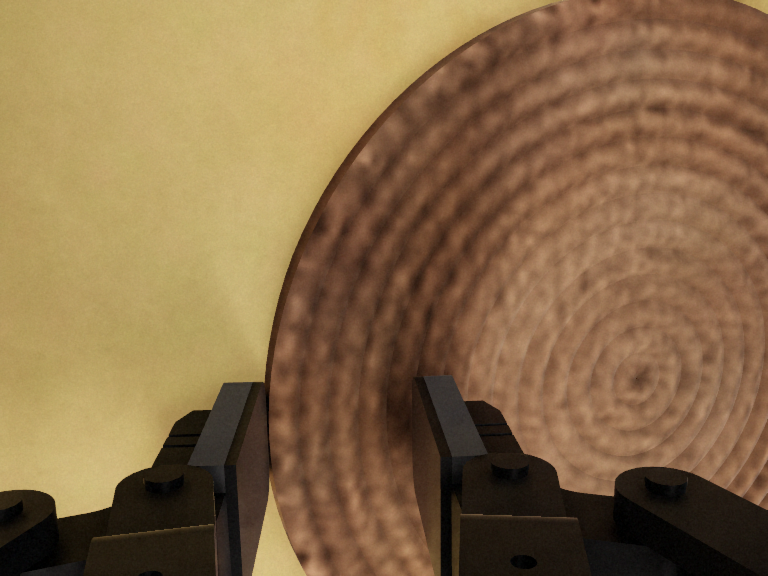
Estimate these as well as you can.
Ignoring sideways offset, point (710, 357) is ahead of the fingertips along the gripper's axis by 35 millimeters.
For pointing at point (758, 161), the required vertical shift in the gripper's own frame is up.
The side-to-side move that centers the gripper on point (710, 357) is 79 millimeters to the right.
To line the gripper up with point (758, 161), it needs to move 87 millimeters to the right.
